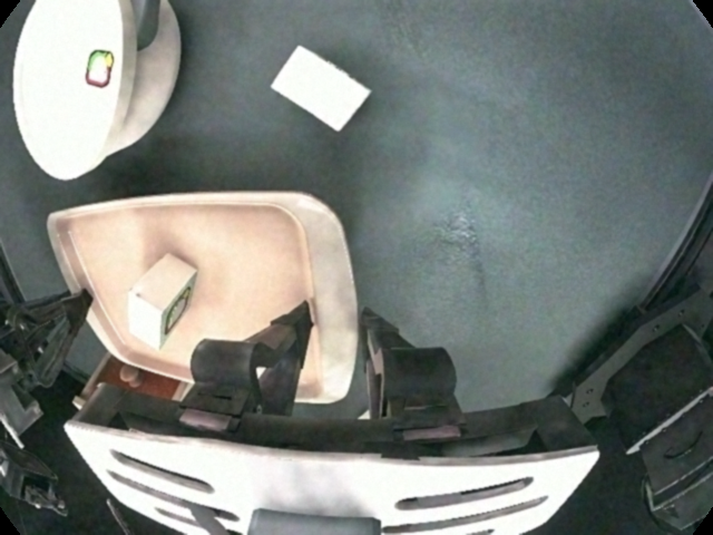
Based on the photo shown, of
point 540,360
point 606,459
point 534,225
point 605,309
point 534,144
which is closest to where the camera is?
point 534,144

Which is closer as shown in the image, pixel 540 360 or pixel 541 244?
pixel 541 244

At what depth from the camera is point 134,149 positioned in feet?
0.498

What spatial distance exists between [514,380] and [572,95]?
263mm

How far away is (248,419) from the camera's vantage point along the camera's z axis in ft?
0.212

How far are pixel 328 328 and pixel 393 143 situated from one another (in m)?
0.103

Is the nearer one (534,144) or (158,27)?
(158,27)

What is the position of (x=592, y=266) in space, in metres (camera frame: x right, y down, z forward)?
(0.183, 0.000, 0.179)

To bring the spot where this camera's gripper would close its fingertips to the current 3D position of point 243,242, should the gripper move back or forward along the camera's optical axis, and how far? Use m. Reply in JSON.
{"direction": "back", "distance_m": 0.019}

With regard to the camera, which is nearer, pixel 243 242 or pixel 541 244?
pixel 243 242

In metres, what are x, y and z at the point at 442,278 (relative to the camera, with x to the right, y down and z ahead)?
(0.058, 0.007, 0.195)

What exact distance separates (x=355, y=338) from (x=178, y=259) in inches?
4.15

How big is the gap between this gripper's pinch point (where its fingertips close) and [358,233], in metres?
0.060

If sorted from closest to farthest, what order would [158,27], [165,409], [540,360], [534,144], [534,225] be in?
[165,409] < [158,27] < [534,144] < [534,225] < [540,360]

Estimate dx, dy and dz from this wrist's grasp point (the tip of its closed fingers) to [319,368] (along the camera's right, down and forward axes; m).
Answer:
(-0.011, 0.029, 0.016)

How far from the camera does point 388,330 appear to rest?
0.391 ft

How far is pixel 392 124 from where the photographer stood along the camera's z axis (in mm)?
141

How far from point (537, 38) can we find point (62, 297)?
1.199ft

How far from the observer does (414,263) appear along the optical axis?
19.0cm

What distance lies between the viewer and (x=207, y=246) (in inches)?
5.46

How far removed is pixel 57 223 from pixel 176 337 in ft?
0.404

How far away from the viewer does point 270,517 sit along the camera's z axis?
0.045 meters

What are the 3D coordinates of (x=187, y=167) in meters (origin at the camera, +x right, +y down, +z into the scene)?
(-0.107, -0.064, 0.160)

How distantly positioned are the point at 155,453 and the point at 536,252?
0.716 feet

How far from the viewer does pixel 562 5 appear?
3.40 inches

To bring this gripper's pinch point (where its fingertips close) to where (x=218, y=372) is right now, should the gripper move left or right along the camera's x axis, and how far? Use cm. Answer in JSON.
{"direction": "left", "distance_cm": 2.8}

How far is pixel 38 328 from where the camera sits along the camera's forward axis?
131 millimetres
